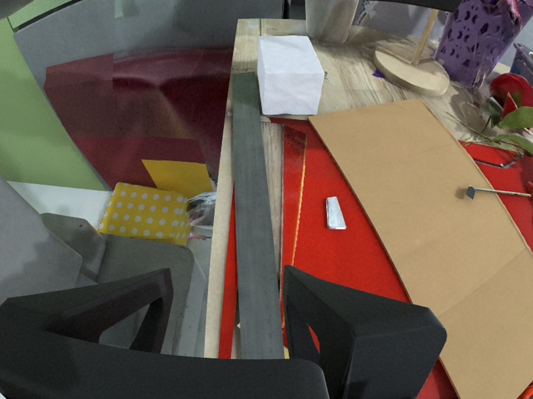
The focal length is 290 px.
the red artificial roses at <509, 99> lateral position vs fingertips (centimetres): right: 34.5
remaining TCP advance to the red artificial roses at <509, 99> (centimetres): 17.9
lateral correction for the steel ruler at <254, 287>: right
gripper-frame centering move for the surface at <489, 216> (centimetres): right: 24.3 and down: 1.1
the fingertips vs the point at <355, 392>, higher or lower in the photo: higher
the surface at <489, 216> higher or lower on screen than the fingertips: higher
